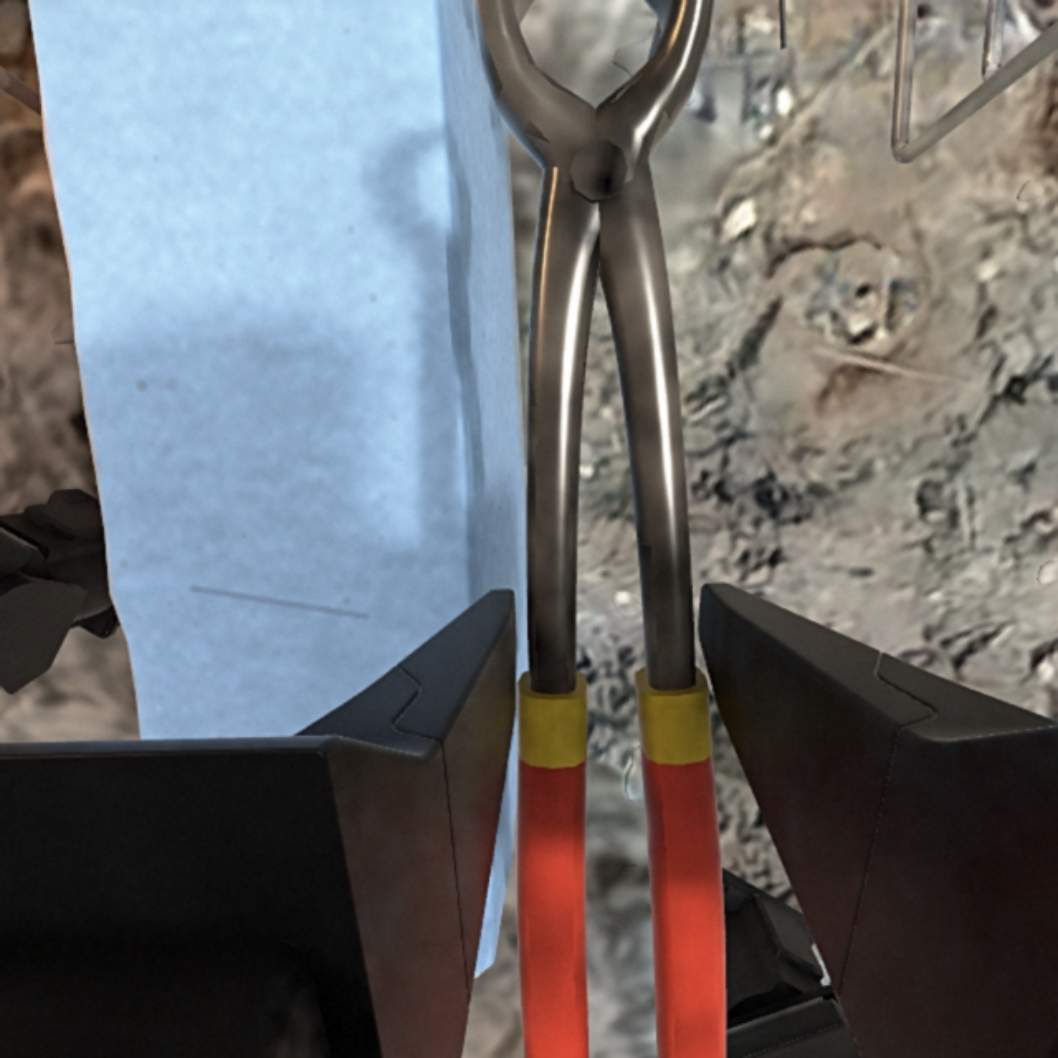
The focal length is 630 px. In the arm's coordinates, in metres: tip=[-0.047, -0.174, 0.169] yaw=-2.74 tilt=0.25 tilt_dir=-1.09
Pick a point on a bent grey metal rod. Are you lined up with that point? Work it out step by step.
Bent grey metal rod: at (1009, 71)
Where the gripper would land: (564, 500)
Gap right in the image ≈ 0.118 m
Gap up in the image ≈ 0.124 m
Image right, in the arm's axes = (cos(yaw), sin(yaw)) = (cos(-2.74), sin(-2.74)) = (-0.920, -0.391)
Image up, in the arm's axes = (-sin(yaw), cos(yaw)) = (0.391, -0.920)
Move = gap right * image right + gap up * image up = 0.118 * (-0.920, -0.391) + 0.124 * (0.391, -0.920) = (-0.060, -0.160) m
New position = tip + move = (-0.047, -0.174) + (-0.060, -0.160) = (-0.107, -0.334) m
Length of the move = sqrt((-0.060)^2 + (-0.160)^2) = 0.171 m
Lined up (within 0.02 m)? 0.171 >= 0.02, so no
